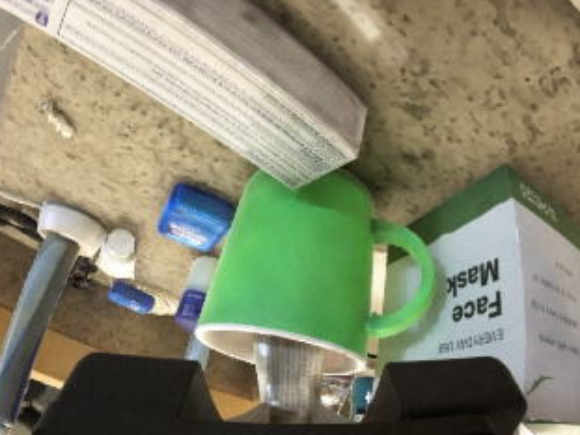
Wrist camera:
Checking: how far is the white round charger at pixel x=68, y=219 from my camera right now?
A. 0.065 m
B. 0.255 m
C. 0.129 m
B. 0.255 m
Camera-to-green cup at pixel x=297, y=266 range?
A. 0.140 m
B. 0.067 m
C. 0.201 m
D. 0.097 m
A. 0.140 m
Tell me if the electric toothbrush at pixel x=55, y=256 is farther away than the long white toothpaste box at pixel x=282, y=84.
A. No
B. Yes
B. Yes
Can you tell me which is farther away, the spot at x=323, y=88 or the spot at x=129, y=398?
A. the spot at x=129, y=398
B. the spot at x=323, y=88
B. the spot at x=323, y=88
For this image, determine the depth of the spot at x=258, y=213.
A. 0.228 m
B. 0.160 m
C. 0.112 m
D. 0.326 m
B. 0.160 m
